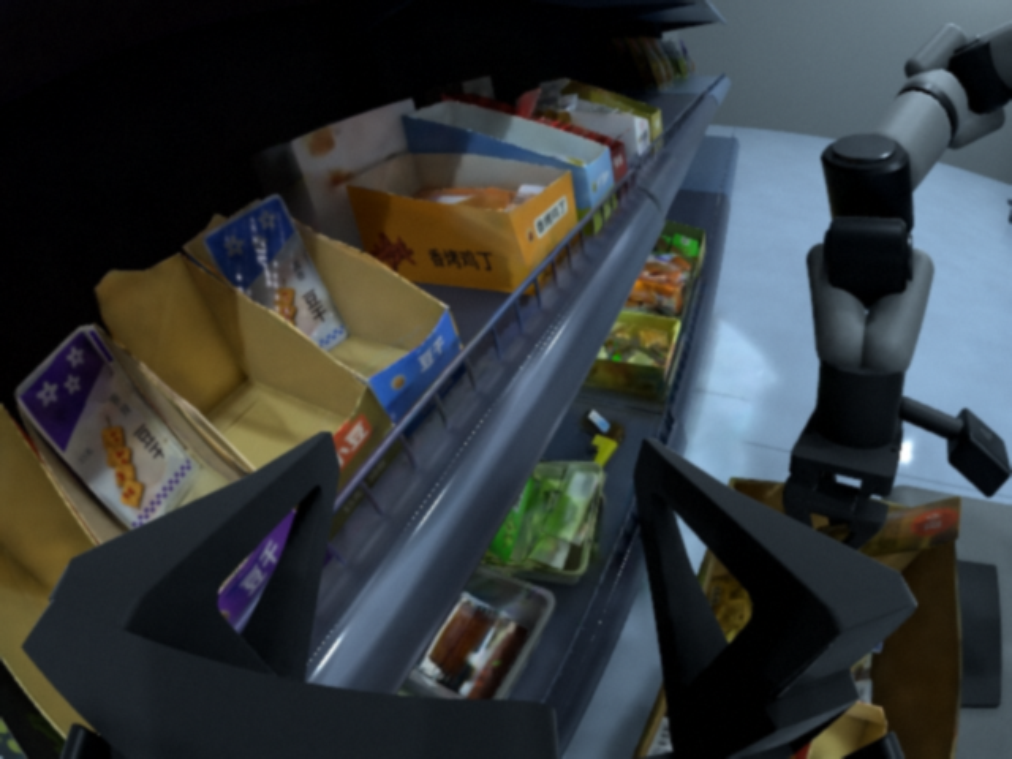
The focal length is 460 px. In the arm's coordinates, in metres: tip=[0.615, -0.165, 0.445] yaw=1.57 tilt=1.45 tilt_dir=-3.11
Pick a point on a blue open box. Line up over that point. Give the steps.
Blue open box: pixel (590, 185)
Spot straight below the gripper: (576, 715)
Error right in the image ≈ 0.080 m
Error up in the image ≈ 0.328 m
Image right, in the arm's axes = (cos(yaw), sin(yaw)) = (cos(1.57), sin(1.57)) = (0.001, 1.000)
Image up, in the arm's axes = (-sin(yaw), cos(yaw)) = (-1.000, 0.001)
Move = error right · image right + error up · image up = 0.080 · (0.001, 1.000) + 0.328 · (-1.000, 0.001) = (-0.328, 0.080) m
Target = tip + move = (0.615, -0.165) + (-0.328, 0.080) = (0.287, -0.085) m
Length of the move = √((-0.328)² + 0.080²) = 0.338 m
Lined up before moving (within 0.02 m)? 0.338 ≥ 0.02, so no
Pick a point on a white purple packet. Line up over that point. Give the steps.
White purple packet: pixel (84, 430)
Spot straight below the gripper: (576, 715)
Error right in the image ≈ -0.252 m
Error up in the image ≈ 0.050 m
Image right, in the arm's axes = (cos(yaw), sin(yaw)) = (cos(1.57), sin(1.57)) = (0.001, 1.000)
Image up, in the arm's axes = (-sin(yaw), cos(yaw)) = (-1.000, 0.001)
Move = error right · image right + error up · image up = -0.252 · (0.001, 1.000) + 0.050 · (-1.000, 0.001) = (-0.050, -0.252) m
Target = tip + move = (0.615, -0.165) + (-0.050, -0.252) = (0.565, -0.417) m
Length of the move = √((-0.050)² + (-0.252)²) = 0.257 m
Lined up before moving (within 0.02 m)? 0.257 ≥ 0.02, so no
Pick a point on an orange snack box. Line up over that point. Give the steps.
Orange snack box: pixel (385, 225)
Spot straight below the gripper: (576, 715)
Error right in the image ≈ -0.103 m
Error up in the image ≈ 0.294 m
Image right, in the arm's axes = (cos(yaw), sin(yaw)) = (cos(1.57), sin(1.57)) = (0.001, 1.000)
Image up, in the arm's axes = (-sin(yaw), cos(yaw)) = (-1.000, 0.001)
Move = error right · image right + error up · image up = -0.103 · (0.001, 1.000) + 0.294 · (-1.000, 0.001) = (-0.294, -0.103) m
Target = tip + move = (0.615, -0.165) + (-0.294, -0.103) = (0.321, -0.268) m
Length of the move = √((-0.294)² + (-0.103)²) = 0.312 m
Lined up before moving (within 0.02 m)? 0.312 ≥ 0.02, so no
